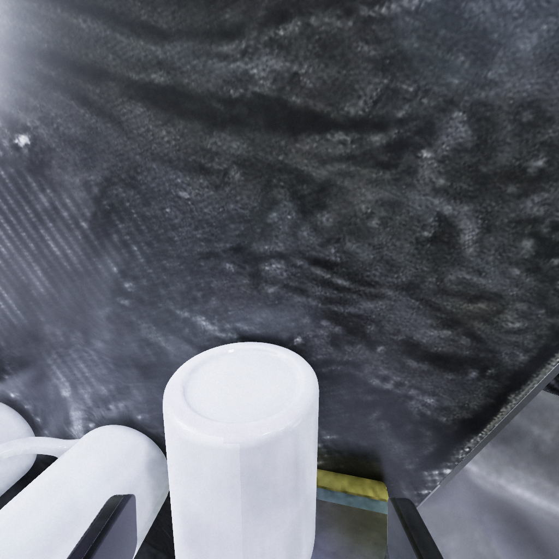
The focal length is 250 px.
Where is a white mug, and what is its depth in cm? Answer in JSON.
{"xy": [210, 407], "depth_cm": 9.4}
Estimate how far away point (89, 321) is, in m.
0.16
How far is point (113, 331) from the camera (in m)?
0.16
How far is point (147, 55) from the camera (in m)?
0.12
